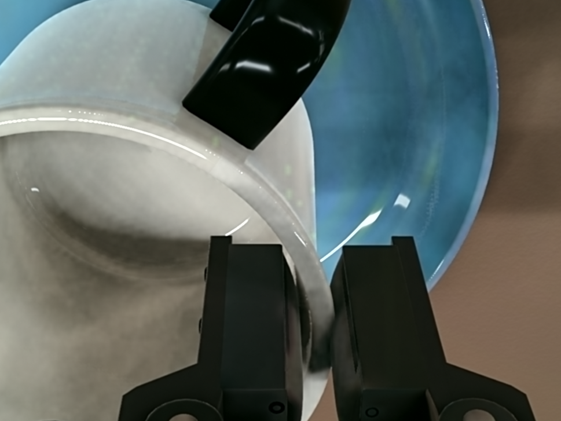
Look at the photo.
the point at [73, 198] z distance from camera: 0.243 m.
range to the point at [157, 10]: 0.201 m.
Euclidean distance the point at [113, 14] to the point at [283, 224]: 0.076 m.
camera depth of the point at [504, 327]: 0.315 m.
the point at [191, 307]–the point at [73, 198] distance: 0.046 m.
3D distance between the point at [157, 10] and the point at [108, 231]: 0.074 m.
